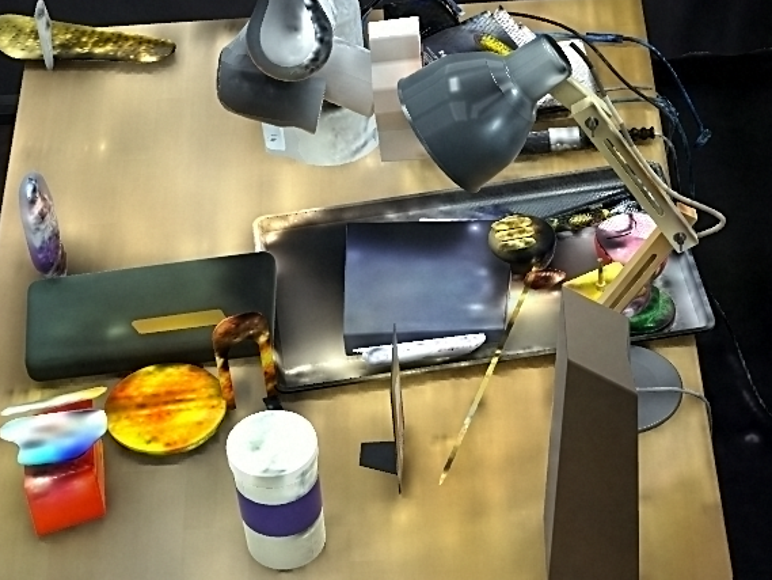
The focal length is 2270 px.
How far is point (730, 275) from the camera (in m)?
3.816
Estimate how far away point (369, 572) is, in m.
2.526
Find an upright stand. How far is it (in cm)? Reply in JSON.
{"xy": [390, 461], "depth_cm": 264.7}
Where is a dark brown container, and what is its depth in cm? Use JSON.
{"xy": [608, 435], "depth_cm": 224.1}
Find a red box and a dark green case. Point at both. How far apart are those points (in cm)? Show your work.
Red box: pixel (52, 478), depth ≈ 255.6 cm
Dark green case: pixel (198, 296), depth ≈ 282.4 cm
Offset across the image ≈ 24.6 cm
Depth offset = 282.4 − 255.6 = 26.8 cm
Total distance = √(offset across the image² + depth offset²) = √(24.6² + 26.8²) = 36.4 cm
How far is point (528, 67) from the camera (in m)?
2.385
